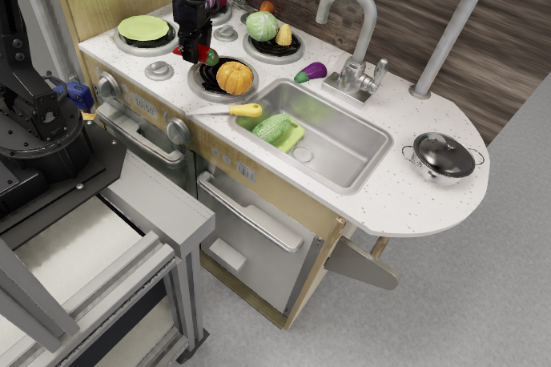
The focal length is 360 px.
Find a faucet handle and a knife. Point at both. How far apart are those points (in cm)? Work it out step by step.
Faucet handle: at (367, 85), depth ~ 66.3 cm
Knife: at (257, 110), depth ~ 63.1 cm
Gap in the image plane ~ 20.6 cm
Depth gap = 66.3 - 63.1 = 3.2 cm
Distance = sqrt(gap in the image plane**2 + depth gap**2) = sqrt(20.6**2 + 3.2**2) = 20.8 cm
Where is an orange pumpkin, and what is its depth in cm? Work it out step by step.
Position in the image: (224, 78)
Edges: (216, 75), (250, 83)
Apparent span = sqrt((250 - 216)**2 + (83 - 75)**2) = 35 px
Physical span ~ 6.1 cm
Distance from the camera = focal length * physical span / apparent span = 360 * 6.1 / 35 = 62.7 cm
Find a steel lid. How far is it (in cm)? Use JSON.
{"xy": [431, 149], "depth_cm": 57.6}
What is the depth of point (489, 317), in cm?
102.1
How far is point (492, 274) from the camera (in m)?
1.110
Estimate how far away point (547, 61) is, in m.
0.601
